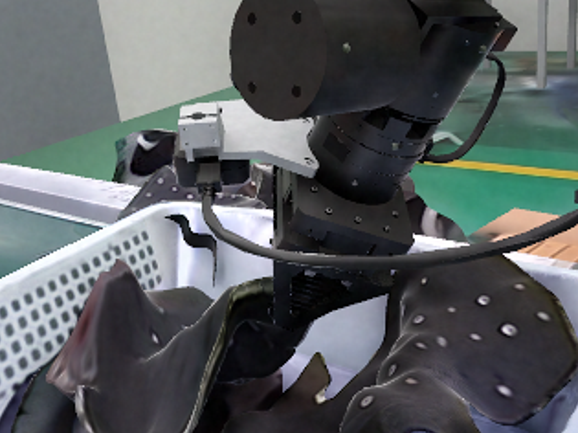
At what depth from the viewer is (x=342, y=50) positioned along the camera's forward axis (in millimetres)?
262

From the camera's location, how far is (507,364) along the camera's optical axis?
0.40 metres

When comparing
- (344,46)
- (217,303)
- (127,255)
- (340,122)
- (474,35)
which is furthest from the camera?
(127,255)

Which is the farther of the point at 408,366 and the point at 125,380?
the point at 125,380

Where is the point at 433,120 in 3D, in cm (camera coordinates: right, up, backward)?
(7.1, 4.8, -35.0)

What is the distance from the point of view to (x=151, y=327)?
506 millimetres

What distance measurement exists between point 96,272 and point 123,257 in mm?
29

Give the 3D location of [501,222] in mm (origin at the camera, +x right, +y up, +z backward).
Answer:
(362, -10, -1227)

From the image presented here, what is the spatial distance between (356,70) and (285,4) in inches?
1.49

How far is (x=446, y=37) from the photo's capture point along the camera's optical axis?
30.9 centimetres

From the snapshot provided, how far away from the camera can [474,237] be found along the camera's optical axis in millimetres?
1165

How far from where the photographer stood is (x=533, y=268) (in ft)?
1.46

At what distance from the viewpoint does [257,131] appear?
36.8cm

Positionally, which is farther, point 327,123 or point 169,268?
point 169,268

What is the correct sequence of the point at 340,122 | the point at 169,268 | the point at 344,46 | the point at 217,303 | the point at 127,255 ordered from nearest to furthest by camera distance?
the point at 344,46 → the point at 340,122 → the point at 217,303 → the point at 127,255 → the point at 169,268

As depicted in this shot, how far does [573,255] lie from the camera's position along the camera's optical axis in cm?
107.1

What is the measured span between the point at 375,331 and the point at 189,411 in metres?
0.16

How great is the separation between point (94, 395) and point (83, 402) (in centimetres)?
1.2

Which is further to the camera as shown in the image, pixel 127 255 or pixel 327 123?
pixel 127 255

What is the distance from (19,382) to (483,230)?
0.89 m

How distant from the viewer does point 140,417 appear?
0.43 m

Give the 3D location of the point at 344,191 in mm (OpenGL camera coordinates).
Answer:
(28, 13, -364)

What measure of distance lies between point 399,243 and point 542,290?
121 millimetres
